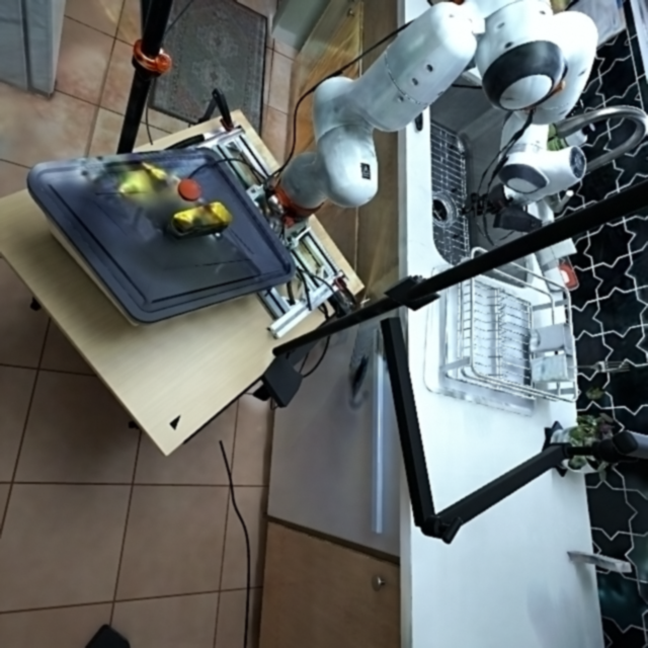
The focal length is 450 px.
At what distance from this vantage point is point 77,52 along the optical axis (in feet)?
5.769

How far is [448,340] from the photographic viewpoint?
112.9 centimetres

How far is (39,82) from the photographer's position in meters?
1.573

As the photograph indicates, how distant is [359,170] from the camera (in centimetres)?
80.8

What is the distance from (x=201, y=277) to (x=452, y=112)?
4.085ft

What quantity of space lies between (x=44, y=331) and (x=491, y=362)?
1.404 m

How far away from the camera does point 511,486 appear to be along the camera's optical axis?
2.332ft

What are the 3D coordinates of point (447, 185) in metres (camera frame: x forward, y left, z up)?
(1.627, -0.447, 0.502)

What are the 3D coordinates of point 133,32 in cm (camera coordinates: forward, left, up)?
(189.9, 80.9, 123.5)

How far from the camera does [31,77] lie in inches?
61.30

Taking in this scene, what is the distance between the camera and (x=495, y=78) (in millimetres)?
623

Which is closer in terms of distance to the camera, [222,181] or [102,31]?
[222,181]

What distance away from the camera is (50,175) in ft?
2.466

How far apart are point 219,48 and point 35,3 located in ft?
3.111

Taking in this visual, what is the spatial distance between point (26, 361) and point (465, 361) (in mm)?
1343

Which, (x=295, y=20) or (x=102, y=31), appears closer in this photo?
(x=102, y=31)

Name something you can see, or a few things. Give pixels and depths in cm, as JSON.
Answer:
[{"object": "yellow black block", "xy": [199, 224], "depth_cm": 80.9}, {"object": "utensil holder", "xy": [558, 332], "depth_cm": 117.4}, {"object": "faucet spout", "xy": [642, 119], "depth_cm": 113.9}, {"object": "sink bottom grid", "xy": [448, 232], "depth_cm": 159.7}, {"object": "rounded rectangular tray", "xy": [122, 200], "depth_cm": 80.2}, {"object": "metal dish rack", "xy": [554, 396], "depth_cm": 108.7}]

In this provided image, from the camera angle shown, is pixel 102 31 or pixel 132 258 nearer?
pixel 132 258
